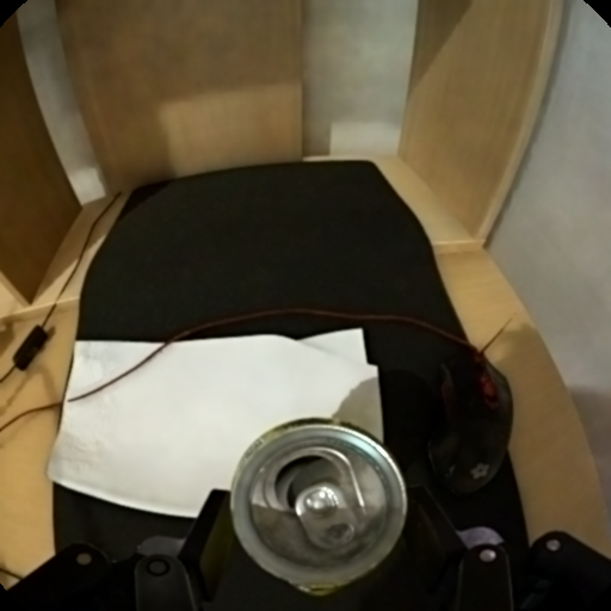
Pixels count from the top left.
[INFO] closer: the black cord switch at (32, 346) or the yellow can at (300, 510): yellow can
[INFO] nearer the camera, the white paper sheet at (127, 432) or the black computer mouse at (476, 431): black computer mouse
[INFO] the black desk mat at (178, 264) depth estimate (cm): 27.1
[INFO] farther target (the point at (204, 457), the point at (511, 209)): point at (511, 209)
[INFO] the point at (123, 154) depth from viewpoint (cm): 33.5
